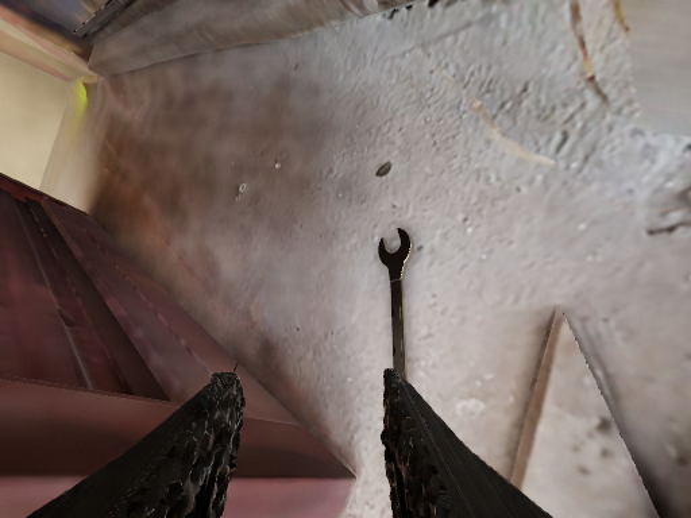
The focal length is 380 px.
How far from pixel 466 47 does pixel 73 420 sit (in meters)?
0.346

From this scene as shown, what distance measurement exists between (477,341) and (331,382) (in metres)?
0.133

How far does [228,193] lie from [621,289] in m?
0.447

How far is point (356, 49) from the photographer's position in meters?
0.387

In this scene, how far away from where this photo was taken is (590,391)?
0.635 ft

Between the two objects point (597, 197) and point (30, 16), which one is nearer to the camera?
point (597, 197)

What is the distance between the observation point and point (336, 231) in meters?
0.361

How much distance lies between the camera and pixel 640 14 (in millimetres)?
212

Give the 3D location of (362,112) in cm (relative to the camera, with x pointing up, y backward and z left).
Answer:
(14.5, -37.6, -1.7)

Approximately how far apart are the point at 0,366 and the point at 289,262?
23.3 centimetres

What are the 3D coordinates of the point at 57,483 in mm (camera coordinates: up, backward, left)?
(-84, -143, 108)

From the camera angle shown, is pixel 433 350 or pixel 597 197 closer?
pixel 597 197

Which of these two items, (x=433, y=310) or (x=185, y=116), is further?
(x=185, y=116)

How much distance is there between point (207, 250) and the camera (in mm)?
524

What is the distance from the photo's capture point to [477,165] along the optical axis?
27.6cm

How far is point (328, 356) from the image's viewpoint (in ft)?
1.087

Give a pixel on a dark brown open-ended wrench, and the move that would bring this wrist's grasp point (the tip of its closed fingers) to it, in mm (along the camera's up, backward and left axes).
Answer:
(400,265), offset (29, -195, -51)

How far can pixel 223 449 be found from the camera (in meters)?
0.085
